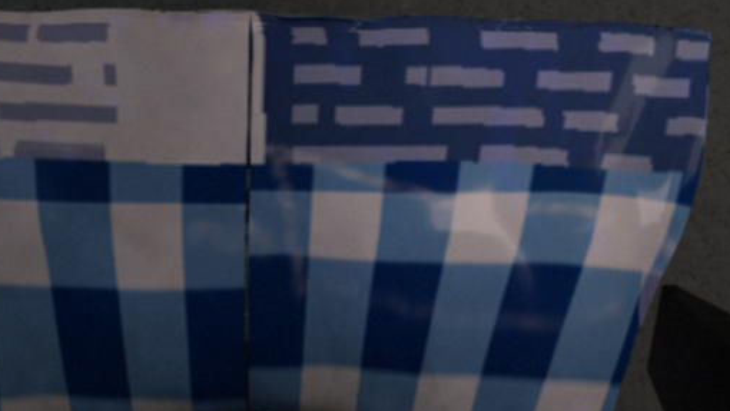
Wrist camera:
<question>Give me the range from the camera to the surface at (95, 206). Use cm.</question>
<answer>5.5 centimetres</answer>
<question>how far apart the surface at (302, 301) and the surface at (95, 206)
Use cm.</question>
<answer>1.8 centimetres</answer>
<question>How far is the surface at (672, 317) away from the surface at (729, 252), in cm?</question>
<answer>20.8 centimetres</answer>
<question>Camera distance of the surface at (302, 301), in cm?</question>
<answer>5.8 centimetres</answer>
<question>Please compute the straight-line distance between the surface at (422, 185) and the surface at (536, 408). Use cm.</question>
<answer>2.0 centimetres</answer>
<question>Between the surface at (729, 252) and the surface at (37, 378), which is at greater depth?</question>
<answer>The surface at (729, 252)</answer>
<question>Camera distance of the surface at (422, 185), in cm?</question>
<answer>5.5 centimetres</answer>
